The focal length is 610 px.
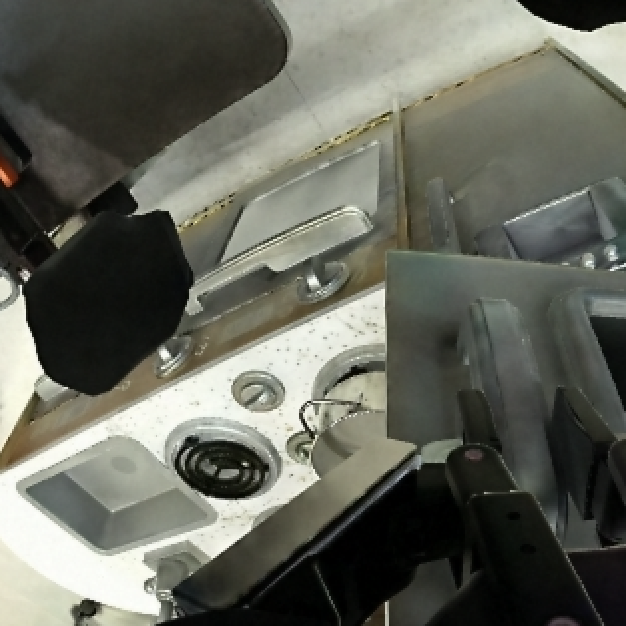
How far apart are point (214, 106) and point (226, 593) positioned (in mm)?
269

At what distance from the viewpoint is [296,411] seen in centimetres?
61.7

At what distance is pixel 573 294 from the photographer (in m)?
0.240

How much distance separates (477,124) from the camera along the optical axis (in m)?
0.721

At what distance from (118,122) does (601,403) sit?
0.271 m

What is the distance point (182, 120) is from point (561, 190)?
1.121 ft

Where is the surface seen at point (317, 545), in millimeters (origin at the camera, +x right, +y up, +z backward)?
(0, -37, -93)

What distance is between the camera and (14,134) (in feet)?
1.030

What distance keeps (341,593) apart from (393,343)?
13.5 centimetres

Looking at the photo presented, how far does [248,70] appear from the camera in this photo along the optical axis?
0.289m

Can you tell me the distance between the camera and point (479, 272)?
271 mm

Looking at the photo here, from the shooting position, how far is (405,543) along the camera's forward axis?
0.373ft

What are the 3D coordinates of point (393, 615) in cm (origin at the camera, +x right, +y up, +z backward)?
(1.9, -7.5, -13.8)

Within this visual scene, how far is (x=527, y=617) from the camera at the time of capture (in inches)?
2.64

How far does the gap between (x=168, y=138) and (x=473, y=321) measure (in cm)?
20.1

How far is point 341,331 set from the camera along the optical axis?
55.3cm

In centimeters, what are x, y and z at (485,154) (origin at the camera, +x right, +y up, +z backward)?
(18.4, 17.8, -63.8)

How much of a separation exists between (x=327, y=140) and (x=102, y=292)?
98.9 cm
